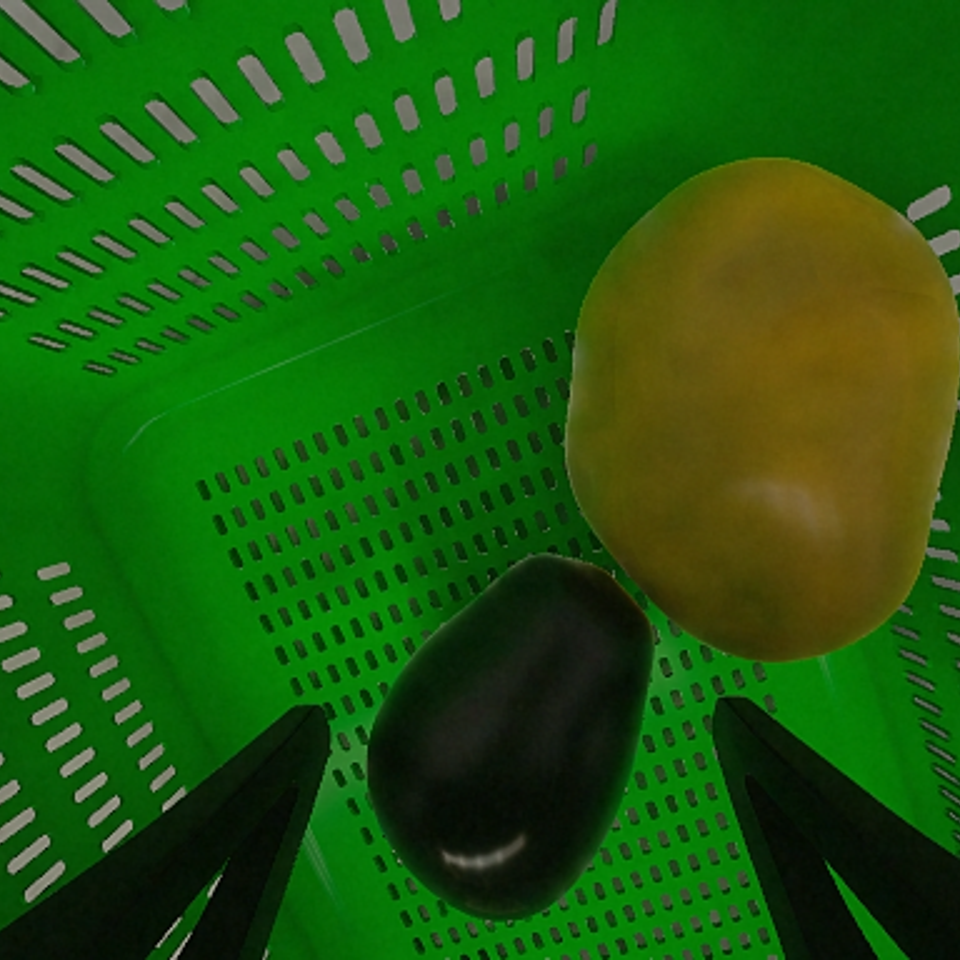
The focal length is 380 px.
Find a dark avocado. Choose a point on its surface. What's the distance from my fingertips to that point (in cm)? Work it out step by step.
Where the fingertips would meet: pixel (517, 724), depth ≈ 8.9 cm
Dark avocado: pixel (501, 773), depth ≈ 6.7 cm
Forward = object depth − fingertip depth = 6.7 − 8.9 = -2.2 cm
Right of the fingertips ≈ -0.3 cm
Down from the fingertips ≈ -0.6 cm
Straight-line distance = √(forward² + right² + down²) = √((-2.2)² + (-0.3)² + (-0.6)²) = 2.3 cm
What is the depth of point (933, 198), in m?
0.109
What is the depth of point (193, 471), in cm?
11.8
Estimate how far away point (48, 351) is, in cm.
8.5
